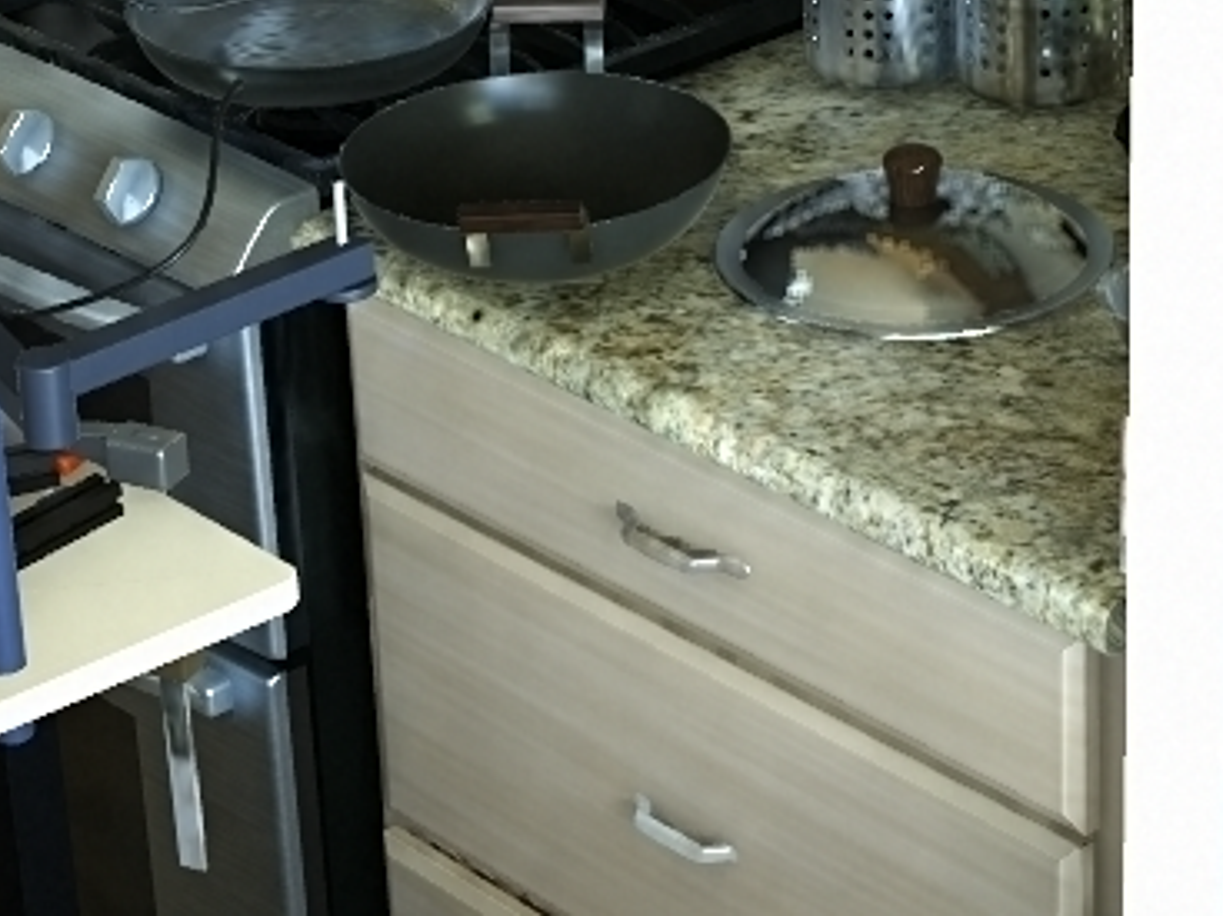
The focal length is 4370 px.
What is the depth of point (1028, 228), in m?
2.895
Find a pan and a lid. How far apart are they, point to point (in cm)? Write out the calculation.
Pan: at (498, 194), depth ≈ 304.2 cm
Lid: at (864, 264), depth ≈ 285.7 cm
Gap in the image plane ≈ 24.8 cm
Depth gap = 304.2 - 285.7 = 18.5 cm
Straight-line distance = sqrt(gap in the image plane^2 + depth gap^2) = sqrt(24.8^2 + 18.5^2) = 30.9 cm
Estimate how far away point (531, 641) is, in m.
2.980
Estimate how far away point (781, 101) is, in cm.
318.2
